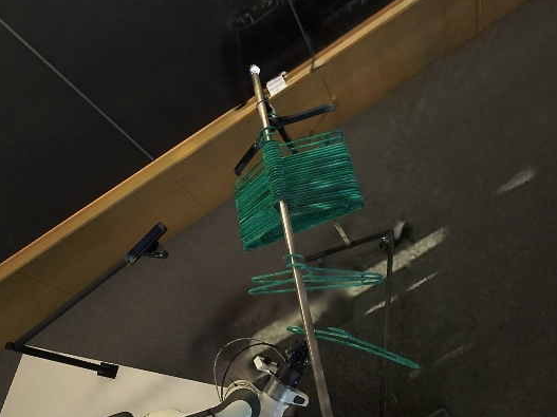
Query: How far back from the lens is the green coat hanger at (329, 333)?
(A) 3.2ft
(B) 5.2ft
Result: (B)
Query: Estimate the true distance between the surface at (104, 374) and the surface at (257, 234).
(A) 2.6ft
(B) 4.1ft
(C) 6.4ft
Result: (B)
Query: Are the camera and the black hanger at (284, 119) separated by more than 10ft?
(A) Yes
(B) No
Result: (B)
Query: What's the front-to-back distance from the surface at (298, 230) to the surface at (135, 387), relative to the camera?
(A) 3.2ft
(B) 7.0ft
(C) 2.2ft
(D) 4.8ft
Result: (C)
Query: Looking at this photo, what's the depth of the surface at (293, 269)?
(A) 3.3ft
(B) 1.5ft
(C) 4.9ft
(D) 2.2ft
Result: (C)
Query: Between the green coat hanger at (329, 333) and the black hanger at (284, 119), what's the distance?
(A) 3.8ft
(B) 2.4ft
(C) 9.3ft
(D) 5.9ft
Result: (B)
